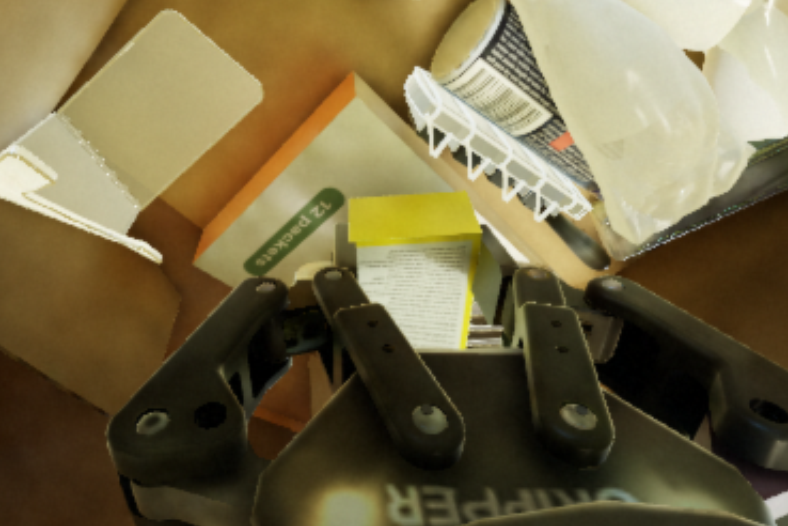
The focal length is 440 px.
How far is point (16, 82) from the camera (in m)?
0.13
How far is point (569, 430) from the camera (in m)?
0.07
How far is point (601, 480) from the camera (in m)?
0.07
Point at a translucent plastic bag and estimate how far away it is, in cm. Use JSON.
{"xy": [639, 80], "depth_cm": 12.6}
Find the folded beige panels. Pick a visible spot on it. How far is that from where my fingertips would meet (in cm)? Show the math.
Where the fingertips would meet: at (410, 244), depth ≈ 17.3 cm
Folded beige panels: at (139, 88), depth ≈ 18.4 cm
Forward = object depth - fingertip depth = 18.4 - 17.3 = 1.1 cm
Right of the fingertips ≈ -10.9 cm
Down from the fingertips ≈ -6.4 cm
Straight-line distance = √(forward² + right² + down²) = √(1.1² + (-10.9)² + (-6.4)²) = 12.7 cm
